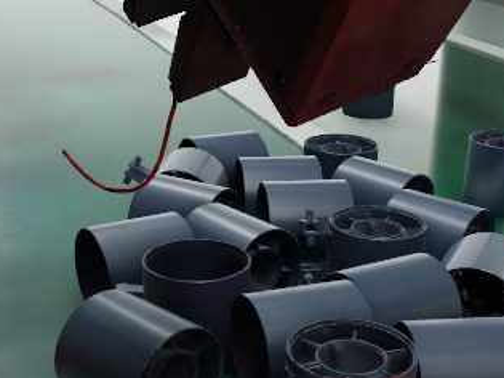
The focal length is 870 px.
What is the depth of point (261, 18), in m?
0.209
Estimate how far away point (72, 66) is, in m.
1.098
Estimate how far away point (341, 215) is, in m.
0.496
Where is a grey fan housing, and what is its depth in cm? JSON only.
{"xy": [119, 357], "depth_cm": 35.7}
